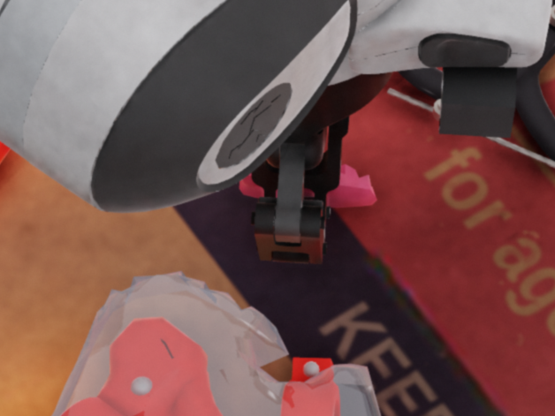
**Question:** From this vantage point, how far off is the point at (100,71)? Give it in m.
**Answer:** 0.674

**Question:** From this vantage point, how far off is the point at (58,62)? Give it in m.
**Answer:** 0.678

**Question:** From this vantage point, how far off is the point at (300,366)? Give it in m.
**Answer:** 0.939

